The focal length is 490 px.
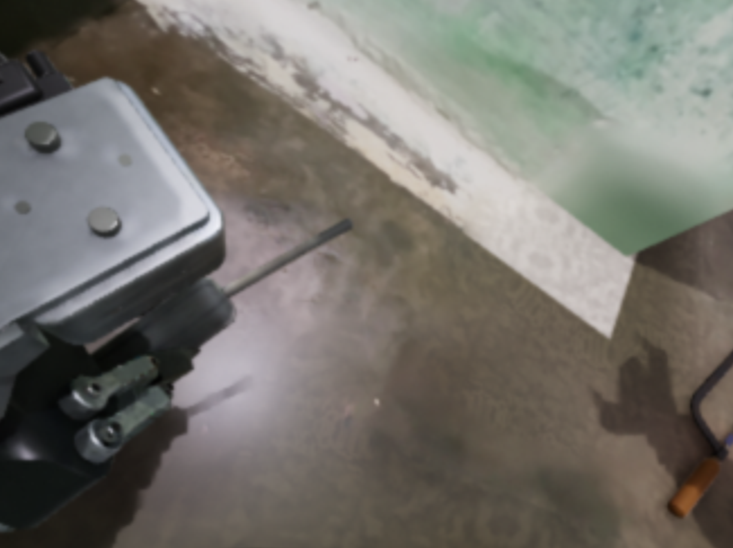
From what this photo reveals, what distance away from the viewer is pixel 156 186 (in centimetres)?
9.9

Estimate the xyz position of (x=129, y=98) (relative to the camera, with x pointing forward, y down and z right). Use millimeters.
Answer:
(108, -37, -50)

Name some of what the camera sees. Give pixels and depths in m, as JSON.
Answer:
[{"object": "hacksaw", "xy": [700, 474], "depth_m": 0.606}]

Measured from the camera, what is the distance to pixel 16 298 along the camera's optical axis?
0.086m

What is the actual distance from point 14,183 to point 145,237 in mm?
24

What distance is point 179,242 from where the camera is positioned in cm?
10.1

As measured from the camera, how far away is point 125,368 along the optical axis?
148 millimetres

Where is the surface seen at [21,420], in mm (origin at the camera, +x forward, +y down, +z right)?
(112, 35, -80)

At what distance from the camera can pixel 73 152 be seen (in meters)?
0.097

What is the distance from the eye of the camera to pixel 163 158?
101 mm

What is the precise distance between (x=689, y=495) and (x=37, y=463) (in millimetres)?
719

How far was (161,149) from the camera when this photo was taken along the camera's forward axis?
0.102m

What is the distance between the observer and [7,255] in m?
0.088

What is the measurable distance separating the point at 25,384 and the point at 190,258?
0.193ft
